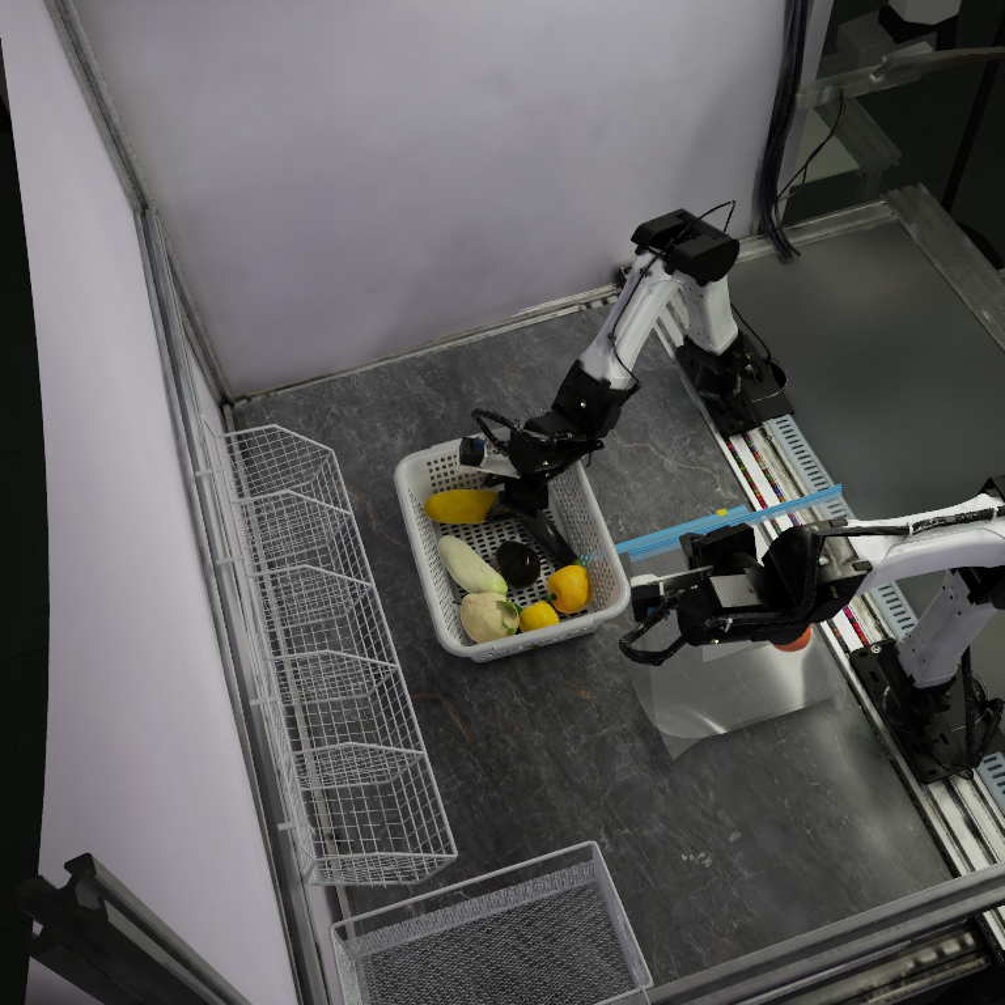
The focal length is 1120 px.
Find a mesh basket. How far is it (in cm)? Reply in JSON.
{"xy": [626, 933], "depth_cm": 102.0}
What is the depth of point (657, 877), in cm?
139.3
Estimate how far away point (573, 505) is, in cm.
164.8
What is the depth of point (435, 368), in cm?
190.2
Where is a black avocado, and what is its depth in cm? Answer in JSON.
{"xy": [522, 562], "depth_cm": 159.5}
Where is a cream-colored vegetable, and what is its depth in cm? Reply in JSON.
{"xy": [486, 627], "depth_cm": 153.3}
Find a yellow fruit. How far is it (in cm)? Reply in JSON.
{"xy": [569, 590], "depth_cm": 156.1}
